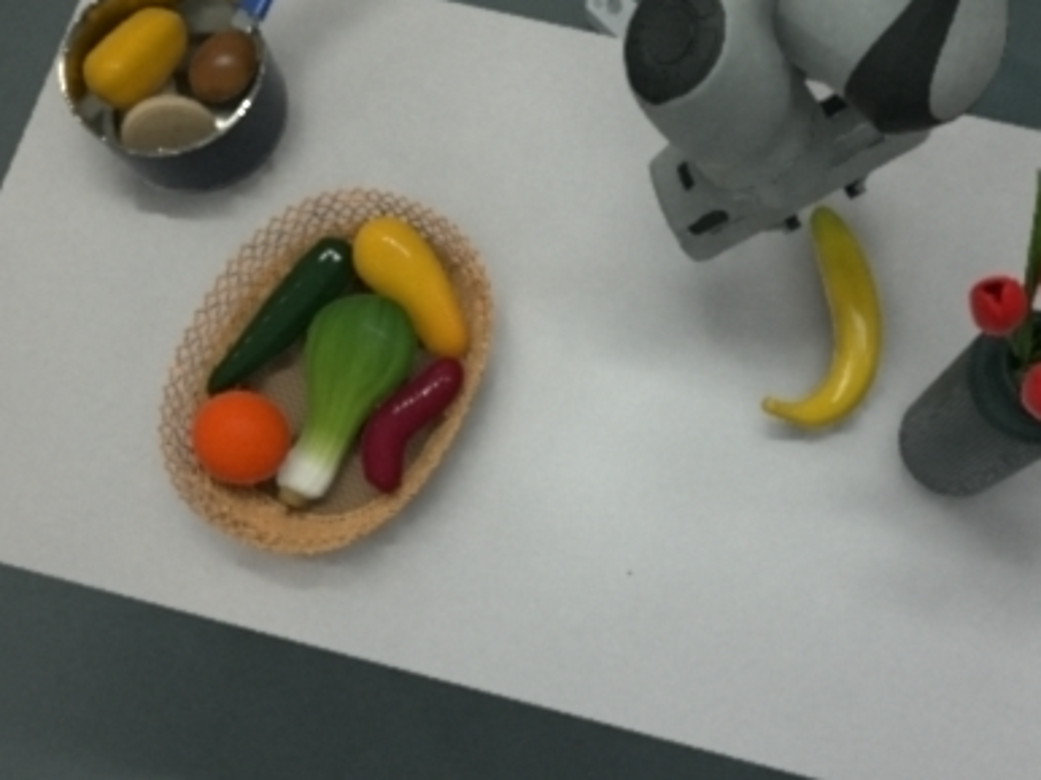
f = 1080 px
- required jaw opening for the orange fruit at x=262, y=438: 7.3 centimeters
